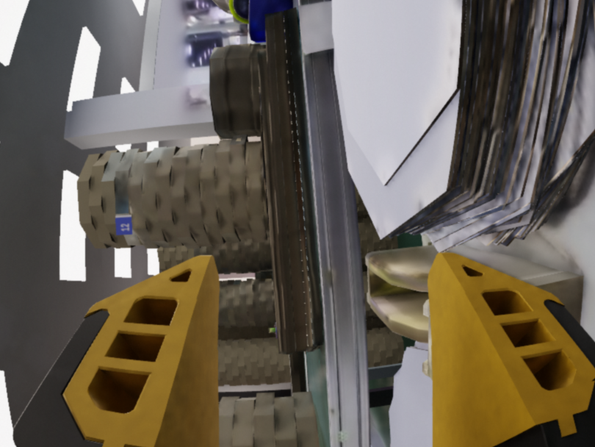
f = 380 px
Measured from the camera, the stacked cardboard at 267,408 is 89.3 centimetres away.
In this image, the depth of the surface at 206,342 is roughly 9.2 centimetres.
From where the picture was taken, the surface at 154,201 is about 123.1 centimetres away.
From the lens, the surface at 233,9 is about 72.5 centimetres away.
